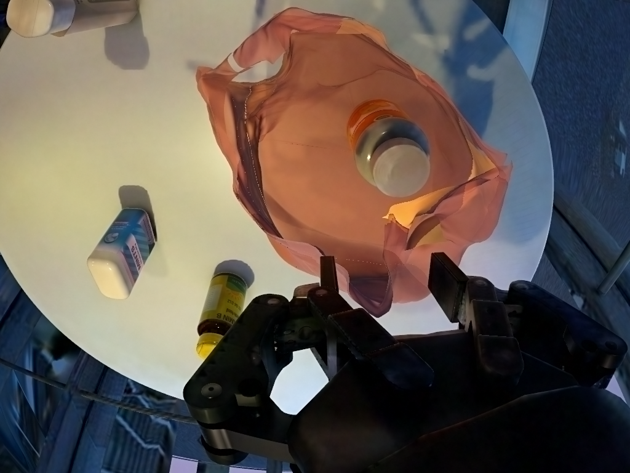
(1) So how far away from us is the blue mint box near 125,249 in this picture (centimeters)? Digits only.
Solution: 28.8
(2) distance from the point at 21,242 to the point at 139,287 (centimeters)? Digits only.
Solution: 23.2
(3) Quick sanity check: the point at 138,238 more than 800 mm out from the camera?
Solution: no
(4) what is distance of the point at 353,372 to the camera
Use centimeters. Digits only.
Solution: 8.2
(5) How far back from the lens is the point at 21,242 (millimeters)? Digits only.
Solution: 372
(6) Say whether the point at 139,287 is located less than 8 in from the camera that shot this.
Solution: no
